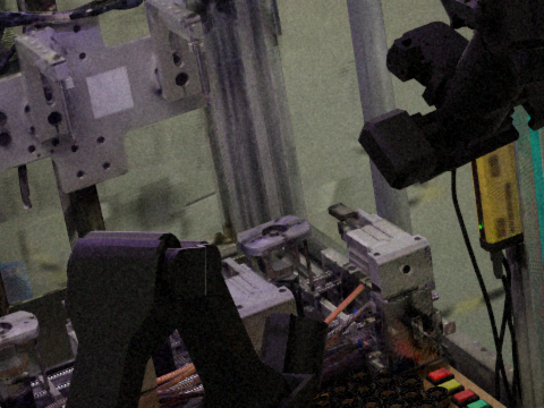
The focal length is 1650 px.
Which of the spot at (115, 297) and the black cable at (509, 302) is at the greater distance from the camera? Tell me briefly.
The black cable at (509, 302).

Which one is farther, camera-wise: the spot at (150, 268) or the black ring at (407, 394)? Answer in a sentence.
The more distant is the black ring at (407, 394).

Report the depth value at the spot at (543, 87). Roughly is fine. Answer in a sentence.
Its depth is about 143 centimetres.

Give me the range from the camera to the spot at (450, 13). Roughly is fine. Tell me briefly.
Roughly 134 centimetres from the viewpoint.

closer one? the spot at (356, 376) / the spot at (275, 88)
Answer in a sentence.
The spot at (356, 376) is nearer.

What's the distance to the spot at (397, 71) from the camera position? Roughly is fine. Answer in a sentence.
I'd say 139 centimetres.

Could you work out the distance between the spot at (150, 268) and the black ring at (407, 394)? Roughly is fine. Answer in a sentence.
They're about 63 centimetres apart.

